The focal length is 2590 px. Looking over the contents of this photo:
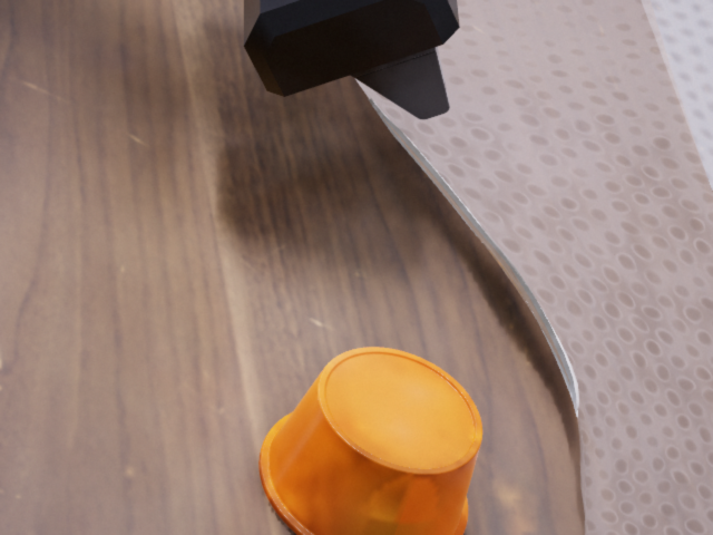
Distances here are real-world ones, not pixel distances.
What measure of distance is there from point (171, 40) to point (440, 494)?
0.23 m

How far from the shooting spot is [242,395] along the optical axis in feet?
2.45

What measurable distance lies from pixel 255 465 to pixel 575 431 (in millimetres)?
110

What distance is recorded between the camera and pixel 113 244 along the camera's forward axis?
0.78 metres

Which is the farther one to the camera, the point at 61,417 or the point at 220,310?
the point at 220,310

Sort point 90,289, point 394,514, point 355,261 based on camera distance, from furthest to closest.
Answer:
point 355,261 > point 90,289 > point 394,514

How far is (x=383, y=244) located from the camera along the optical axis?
0.82m

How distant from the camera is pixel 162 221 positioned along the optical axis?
0.79 metres

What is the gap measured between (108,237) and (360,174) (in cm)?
10.1

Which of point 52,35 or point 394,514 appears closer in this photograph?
point 394,514

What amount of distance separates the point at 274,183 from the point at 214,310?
0.07 metres

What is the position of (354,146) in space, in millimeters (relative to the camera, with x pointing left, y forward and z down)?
(1, 851, -40)

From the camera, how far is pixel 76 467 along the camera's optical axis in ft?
2.31

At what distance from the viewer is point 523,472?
0.76 metres

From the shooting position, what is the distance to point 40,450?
2.308 feet

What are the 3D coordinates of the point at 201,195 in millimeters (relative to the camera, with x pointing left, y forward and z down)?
(48, 806, -22)

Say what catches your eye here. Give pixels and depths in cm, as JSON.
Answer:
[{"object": "orange cup", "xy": [367, 409], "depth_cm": 70.9}]

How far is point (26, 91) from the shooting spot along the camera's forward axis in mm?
816
